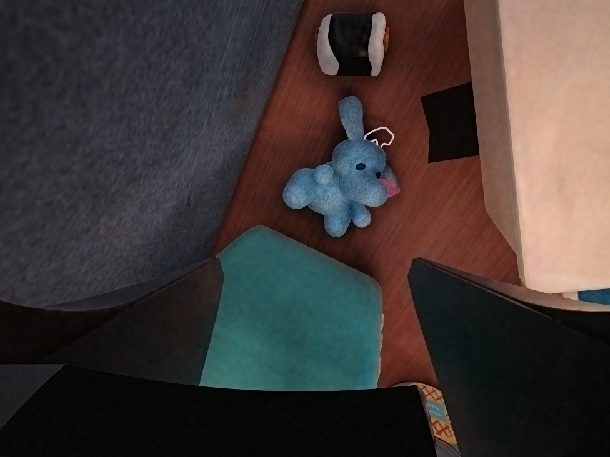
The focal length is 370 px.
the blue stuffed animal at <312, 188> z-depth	0.232 m.
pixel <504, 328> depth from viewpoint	0.078 m.
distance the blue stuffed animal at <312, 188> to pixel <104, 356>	0.180 m.
